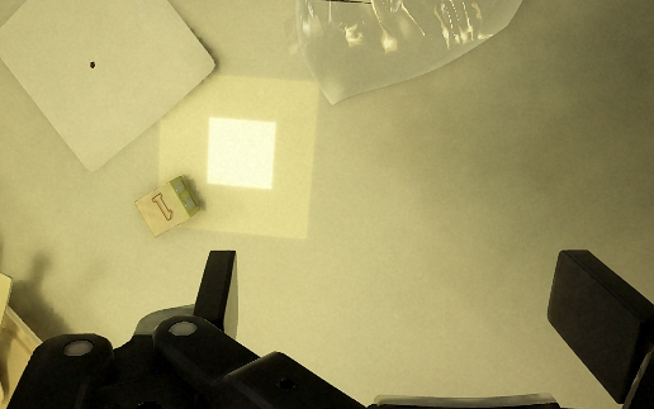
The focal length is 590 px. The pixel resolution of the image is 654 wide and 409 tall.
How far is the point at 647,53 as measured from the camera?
0.407m

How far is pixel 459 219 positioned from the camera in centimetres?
42.9

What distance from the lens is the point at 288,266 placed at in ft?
1.439

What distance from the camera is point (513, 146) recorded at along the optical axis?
419mm

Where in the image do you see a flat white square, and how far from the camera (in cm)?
[104, 89], 41.7 cm

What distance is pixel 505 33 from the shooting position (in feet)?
1.334

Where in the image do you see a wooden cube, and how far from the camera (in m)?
(170, 205), 0.401 m

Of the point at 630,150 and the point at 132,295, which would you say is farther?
the point at 132,295

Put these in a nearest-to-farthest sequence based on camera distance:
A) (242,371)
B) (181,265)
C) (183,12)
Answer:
(242,371)
(183,12)
(181,265)

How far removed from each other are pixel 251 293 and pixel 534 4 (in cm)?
27.6

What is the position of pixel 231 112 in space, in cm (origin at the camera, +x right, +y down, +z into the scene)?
(-6.8, -6.5, 41.9)

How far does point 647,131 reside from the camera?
0.416m

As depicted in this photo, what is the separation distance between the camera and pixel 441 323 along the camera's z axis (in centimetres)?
44.3

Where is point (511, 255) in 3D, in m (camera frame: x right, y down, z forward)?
(0.130, 0.037, 0.433)

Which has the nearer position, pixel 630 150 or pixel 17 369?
pixel 630 150

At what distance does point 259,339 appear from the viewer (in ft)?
1.475

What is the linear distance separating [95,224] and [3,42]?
0.145m

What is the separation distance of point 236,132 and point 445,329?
212mm

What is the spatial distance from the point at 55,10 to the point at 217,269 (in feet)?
1.145

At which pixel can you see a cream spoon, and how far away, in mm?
[4,284], 395 mm
